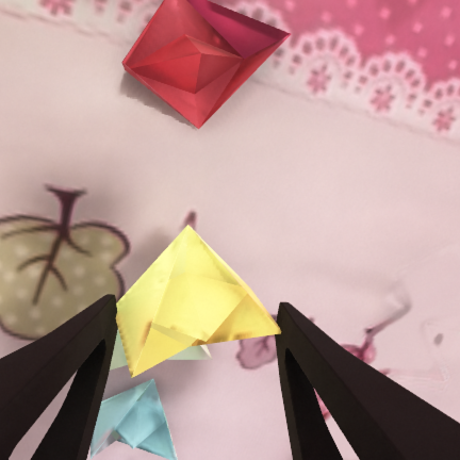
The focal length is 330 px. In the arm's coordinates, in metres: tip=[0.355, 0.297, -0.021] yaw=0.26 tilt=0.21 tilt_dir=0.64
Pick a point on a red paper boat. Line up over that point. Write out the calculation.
Red paper boat: pixel (180, 52)
Going straight down, the gripper lands at: (176, 234)
Error right in the image ≈ 0.000 m
Error up in the image ≈ 0.083 m
Image right, in the arm's axes = (cos(yaw), sin(yaw)) = (cos(0.26), sin(0.26)) = (0.966, 0.257)
Image up, in the arm's axes = (-sin(yaw), cos(yaw)) = (-0.257, 0.966)
Move = error right · image right + error up · image up = 0.000 · (0.966, 0.257) + 0.083 · (-0.257, 0.966) = (-0.021, 0.080) m
Target = tip + move = (0.355, 0.297) + (-0.021, 0.080) = (0.334, 0.377) m
Distance to move = √((-0.021)² + 0.080²) = 0.083 m
Lined up before moving (within 0.02 m)? 0.083 ≥ 0.02, so no
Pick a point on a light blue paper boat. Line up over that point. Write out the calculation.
Light blue paper boat: pixel (136, 420)
Going straight down, the gripper lands at: (176, 234)
Error right in the image ≈ -0.025 m
Error up in the image ≈ -0.117 m
Image right, in the arm's axes = (cos(yaw), sin(yaw)) = (cos(0.26), sin(0.26)) = (0.966, 0.257)
Image up, in the arm's axes = (-sin(yaw), cos(yaw)) = (-0.257, 0.966)
Move = error right · image right + error up · image up = -0.025 · (0.966, 0.257) + (-0.117) · (-0.257, 0.966) = (0.006, -0.119) m
Target = tip + move = (0.355, 0.297) + (0.006, -0.119) = (0.361, 0.178) m
Distance to move = √(0.006² + (-0.119)²) = 0.119 m
Lined up before moving (within 0.02 m)? 0.119 ≥ 0.02, so no
